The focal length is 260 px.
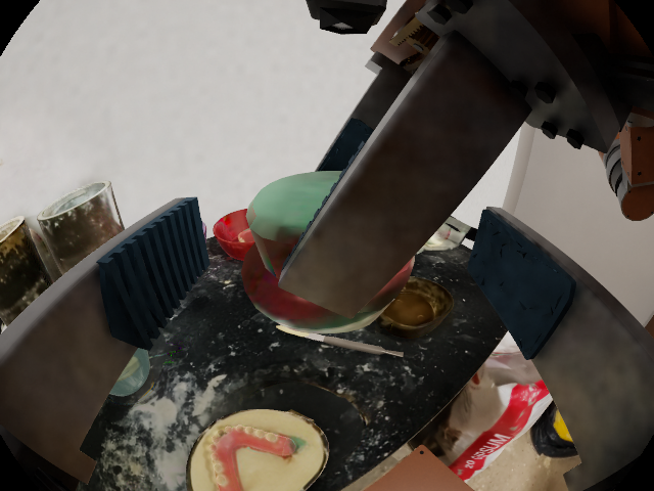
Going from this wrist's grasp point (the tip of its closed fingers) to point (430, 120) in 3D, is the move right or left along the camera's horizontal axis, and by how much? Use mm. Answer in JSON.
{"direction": "right", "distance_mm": 16}

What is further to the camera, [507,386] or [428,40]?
[507,386]

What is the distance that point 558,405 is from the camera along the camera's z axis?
0.03 m

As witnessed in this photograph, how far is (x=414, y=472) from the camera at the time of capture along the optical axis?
47.4 centimetres

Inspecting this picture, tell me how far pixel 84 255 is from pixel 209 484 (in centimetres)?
28.5

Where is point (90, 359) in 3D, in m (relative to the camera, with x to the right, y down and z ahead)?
(-0.045, 0.022, 0.031)

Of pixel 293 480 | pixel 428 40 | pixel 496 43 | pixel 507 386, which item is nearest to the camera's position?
pixel 496 43

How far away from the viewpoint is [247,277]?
0.337 ft

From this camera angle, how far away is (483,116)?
0.04m

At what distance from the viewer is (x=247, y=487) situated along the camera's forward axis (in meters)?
0.11

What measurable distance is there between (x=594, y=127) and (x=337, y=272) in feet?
0.20

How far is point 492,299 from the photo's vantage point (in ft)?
0.20

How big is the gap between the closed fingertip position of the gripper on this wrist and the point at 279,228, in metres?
0.02

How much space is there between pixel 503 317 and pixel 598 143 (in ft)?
0.16

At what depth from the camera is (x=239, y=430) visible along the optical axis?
137 millimetres

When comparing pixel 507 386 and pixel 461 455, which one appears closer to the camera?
pixel 507 386

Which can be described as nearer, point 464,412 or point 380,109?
point 380,109

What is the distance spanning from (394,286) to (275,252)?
50mm

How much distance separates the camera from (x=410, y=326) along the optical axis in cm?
23.6

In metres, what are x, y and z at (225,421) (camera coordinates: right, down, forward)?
(-0.075, 0.129, 0.150)

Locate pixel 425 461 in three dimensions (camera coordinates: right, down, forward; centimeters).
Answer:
(26.6, 58.3, 49.5)

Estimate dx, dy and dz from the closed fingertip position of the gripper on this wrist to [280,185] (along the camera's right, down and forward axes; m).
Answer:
(-0.022, -0.021, 0.026)

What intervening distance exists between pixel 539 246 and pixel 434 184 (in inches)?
1.19

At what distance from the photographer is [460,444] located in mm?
499

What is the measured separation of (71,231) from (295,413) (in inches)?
12.21

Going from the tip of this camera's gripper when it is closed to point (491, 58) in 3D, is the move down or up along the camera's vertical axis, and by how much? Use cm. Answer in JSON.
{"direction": "up", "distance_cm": 3.2}

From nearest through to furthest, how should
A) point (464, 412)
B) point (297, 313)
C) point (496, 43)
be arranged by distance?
point (496, 43) → point (297, 313) → point (464, 412)
